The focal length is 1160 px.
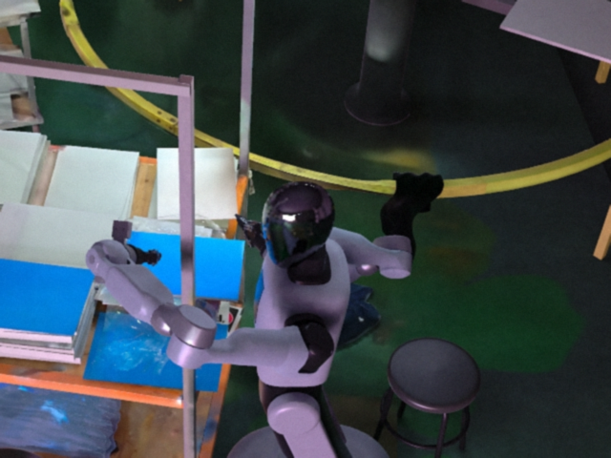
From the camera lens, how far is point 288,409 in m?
3.087

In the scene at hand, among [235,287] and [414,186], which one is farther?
[414,186]

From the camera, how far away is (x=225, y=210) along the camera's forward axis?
367.4 centimetres

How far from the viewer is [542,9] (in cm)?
465.6

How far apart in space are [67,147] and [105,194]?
273 millimetres

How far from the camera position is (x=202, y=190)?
12.260 feet

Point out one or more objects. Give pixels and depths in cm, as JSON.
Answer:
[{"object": "blue sheet", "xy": [175, 380], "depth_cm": 321.1}]

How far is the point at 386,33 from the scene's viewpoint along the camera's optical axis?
16.778ft

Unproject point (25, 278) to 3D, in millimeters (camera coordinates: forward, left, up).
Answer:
(3272, 789, -138)

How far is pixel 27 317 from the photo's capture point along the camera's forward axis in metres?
3.168

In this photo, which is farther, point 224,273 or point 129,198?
point 129,198

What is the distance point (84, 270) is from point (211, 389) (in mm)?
506

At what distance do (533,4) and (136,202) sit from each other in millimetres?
1922

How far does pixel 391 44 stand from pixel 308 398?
2.430m

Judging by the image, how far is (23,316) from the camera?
10.398ft

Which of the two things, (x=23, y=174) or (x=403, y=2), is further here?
(x=403, y=2)

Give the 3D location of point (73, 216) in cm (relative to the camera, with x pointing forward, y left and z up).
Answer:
(351.3, 70.2, 3.9)

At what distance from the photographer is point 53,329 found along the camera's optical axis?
10.302 feet
